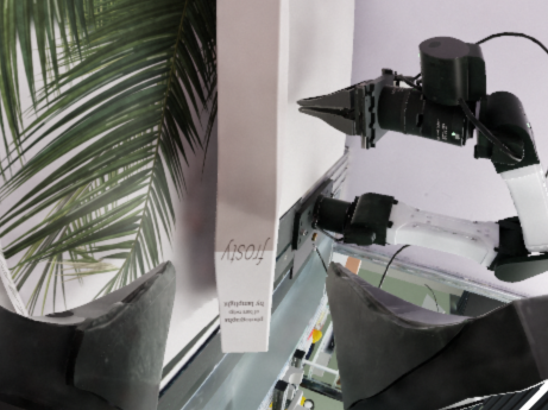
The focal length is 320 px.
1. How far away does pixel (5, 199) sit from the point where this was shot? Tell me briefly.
Looks like 0.085 meters.
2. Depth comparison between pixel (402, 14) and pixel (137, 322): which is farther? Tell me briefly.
Pixel (402, 14) is the farther one.
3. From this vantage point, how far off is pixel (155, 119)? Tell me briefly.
I'd estimate 0.147 meters.
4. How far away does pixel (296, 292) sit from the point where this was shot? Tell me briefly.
Roughly 0.656 meters from the viewpoint.
